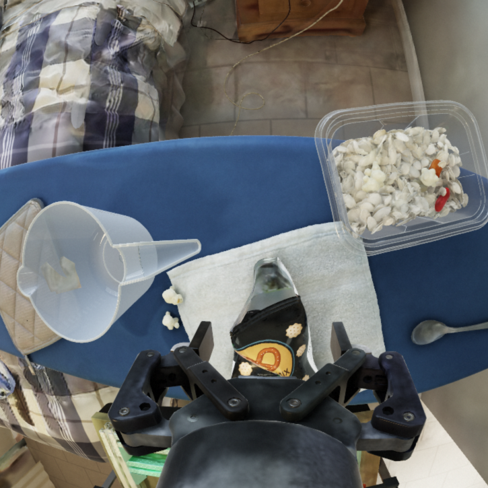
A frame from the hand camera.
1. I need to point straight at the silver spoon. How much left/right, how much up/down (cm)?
19 right, 8 down
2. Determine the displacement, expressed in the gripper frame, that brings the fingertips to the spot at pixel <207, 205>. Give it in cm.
8 left, 8 up, 14 forward
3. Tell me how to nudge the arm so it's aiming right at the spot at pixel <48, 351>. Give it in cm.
38 left, 14 down
